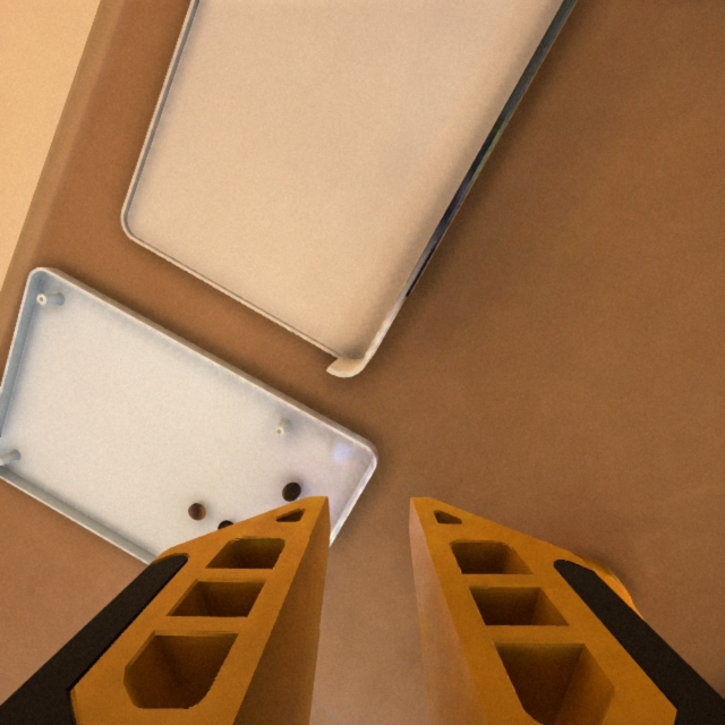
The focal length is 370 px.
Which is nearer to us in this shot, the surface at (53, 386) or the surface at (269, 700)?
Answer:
the surface at (269, 700)
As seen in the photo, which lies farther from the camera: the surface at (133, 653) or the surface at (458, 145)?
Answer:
the surface at (458, 145)
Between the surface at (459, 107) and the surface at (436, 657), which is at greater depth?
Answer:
the surface at (459, 107)
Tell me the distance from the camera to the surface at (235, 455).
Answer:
0.168 meters
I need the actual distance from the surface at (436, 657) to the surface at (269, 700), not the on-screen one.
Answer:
0.029 meters
